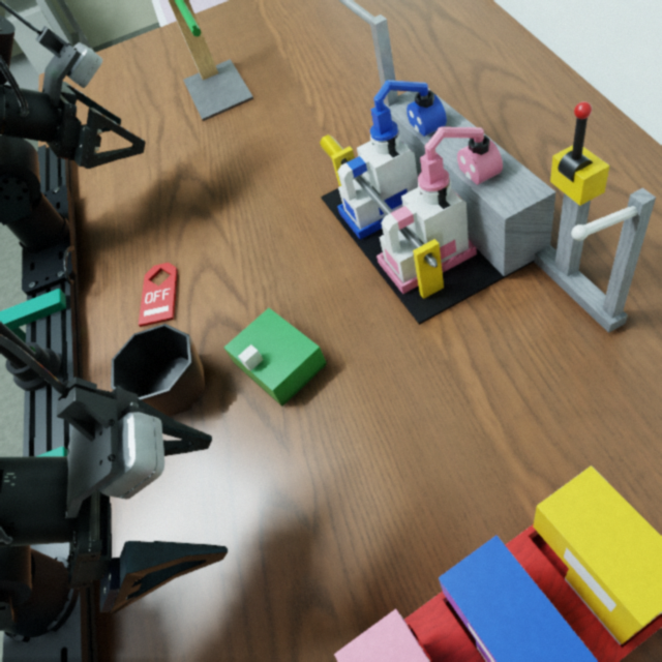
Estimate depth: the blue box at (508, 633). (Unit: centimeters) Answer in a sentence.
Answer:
That's 34.4 centimeters.
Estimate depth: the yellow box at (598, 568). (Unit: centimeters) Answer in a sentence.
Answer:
That's 35.3 centimeters.
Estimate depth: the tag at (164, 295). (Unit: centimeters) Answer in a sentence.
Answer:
That's 74.0 centimeters.
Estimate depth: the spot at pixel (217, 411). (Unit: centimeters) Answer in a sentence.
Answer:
That's 63.0 centimeters.
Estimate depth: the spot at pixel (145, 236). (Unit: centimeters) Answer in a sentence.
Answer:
That's 82.2 centimeters.
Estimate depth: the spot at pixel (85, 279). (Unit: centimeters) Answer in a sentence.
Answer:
That's 79.8 centimeters.
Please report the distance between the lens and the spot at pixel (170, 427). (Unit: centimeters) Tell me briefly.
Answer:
Around 45.3 centimeters.
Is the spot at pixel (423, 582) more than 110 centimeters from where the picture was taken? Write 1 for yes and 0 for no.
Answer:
0
